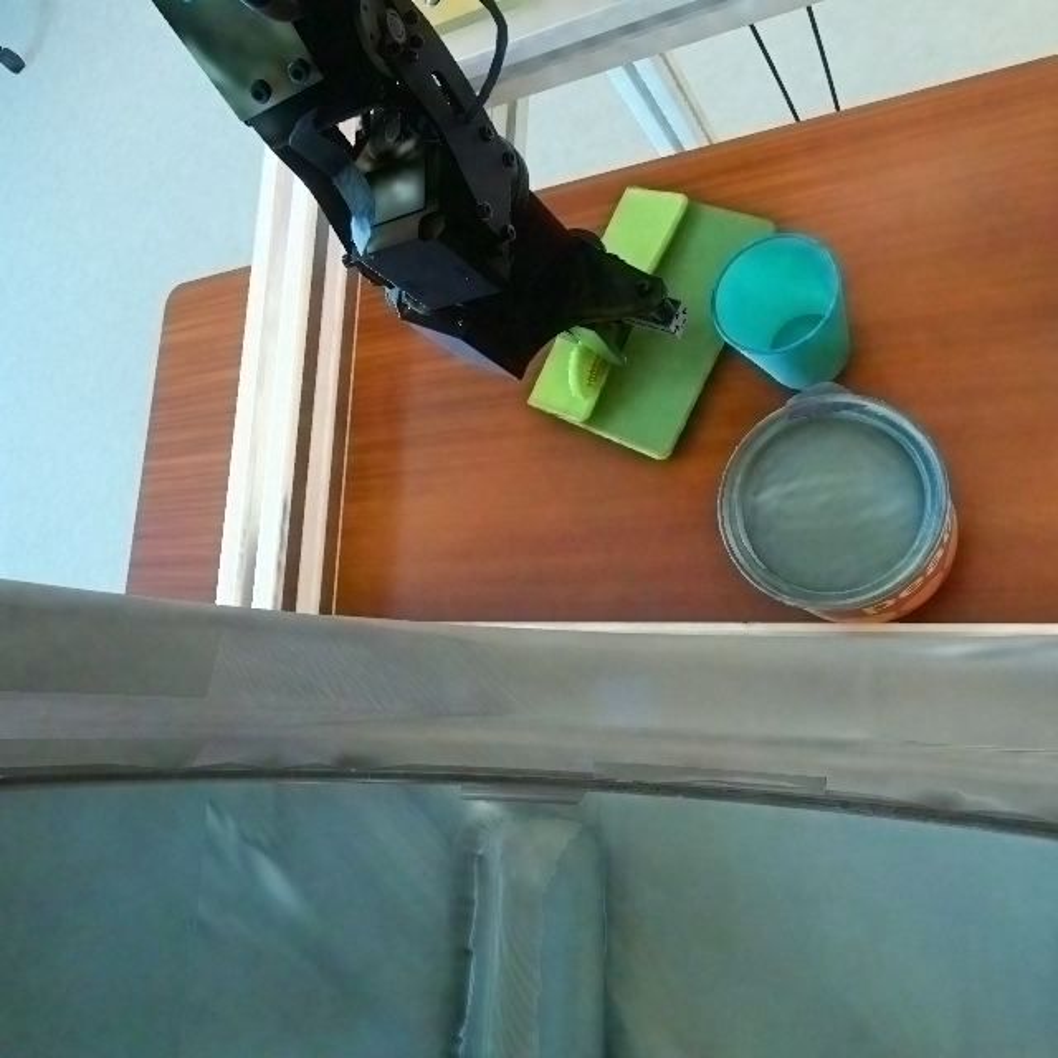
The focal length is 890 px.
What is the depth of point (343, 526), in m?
0.426
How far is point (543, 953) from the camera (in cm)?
19.2
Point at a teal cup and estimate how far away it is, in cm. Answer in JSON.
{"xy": [777, 278], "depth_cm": 30.9}
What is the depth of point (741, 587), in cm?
32.6
